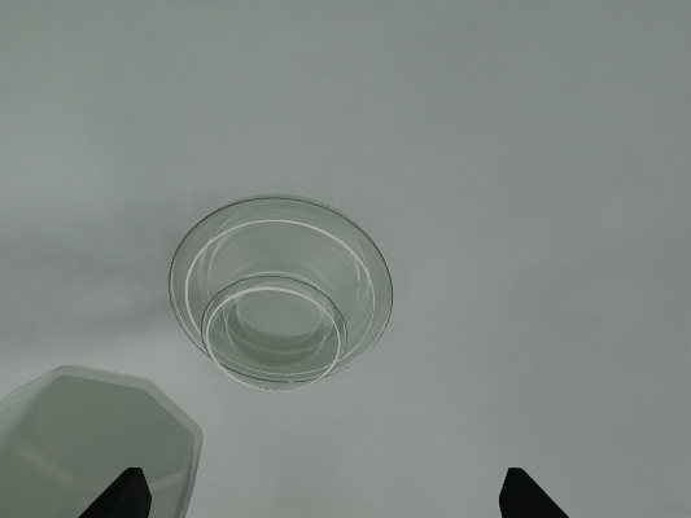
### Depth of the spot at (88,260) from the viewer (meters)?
Its depth is about 0.200 m.

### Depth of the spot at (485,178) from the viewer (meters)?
Its depth is about 0.184 m.

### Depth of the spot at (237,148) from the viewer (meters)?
Its depth is about 0.175 m.

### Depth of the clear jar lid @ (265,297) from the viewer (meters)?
Its depth is about 0.154 m.

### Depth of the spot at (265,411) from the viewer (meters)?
Its depth is about 0.251 m.

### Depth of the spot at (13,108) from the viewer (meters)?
Its depth is about 0.166 m.

